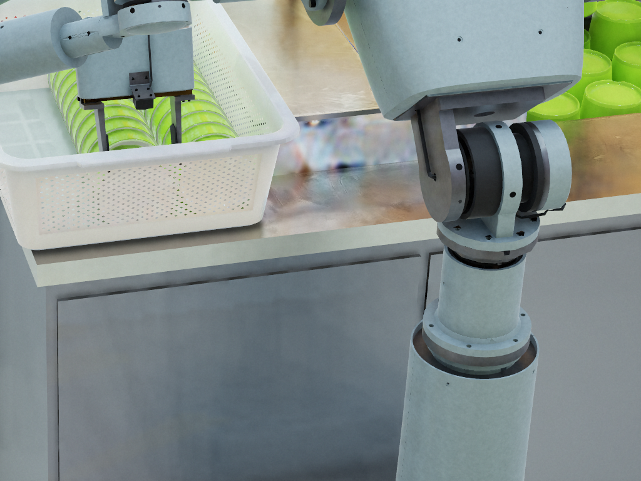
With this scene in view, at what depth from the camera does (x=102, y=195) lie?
2.88m

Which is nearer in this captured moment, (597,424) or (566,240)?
(566,240)

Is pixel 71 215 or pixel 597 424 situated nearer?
pixel 71 215

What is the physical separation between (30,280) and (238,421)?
371 millimetres

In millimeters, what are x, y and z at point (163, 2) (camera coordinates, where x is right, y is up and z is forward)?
(-179, 271, 2452)

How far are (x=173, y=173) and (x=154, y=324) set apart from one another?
9.32 inches

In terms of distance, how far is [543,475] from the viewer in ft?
11.11

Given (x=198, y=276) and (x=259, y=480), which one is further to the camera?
(x=259, y=480)

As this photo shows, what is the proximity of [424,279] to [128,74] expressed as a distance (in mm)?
565

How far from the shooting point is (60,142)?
10.398ft

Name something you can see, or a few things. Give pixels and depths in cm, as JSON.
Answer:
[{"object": "white bin", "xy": [61, 198], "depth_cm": 286.7}]

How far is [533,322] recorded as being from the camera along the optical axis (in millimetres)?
3221

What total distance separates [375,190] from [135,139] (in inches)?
14.58

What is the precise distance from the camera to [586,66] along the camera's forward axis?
3495mm

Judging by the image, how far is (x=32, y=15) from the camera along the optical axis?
2.56m

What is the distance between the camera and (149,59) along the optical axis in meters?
2.84

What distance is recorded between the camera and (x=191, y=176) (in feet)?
9.55

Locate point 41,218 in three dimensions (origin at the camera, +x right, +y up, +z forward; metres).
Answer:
(-0.386, 0.031, 2.979)
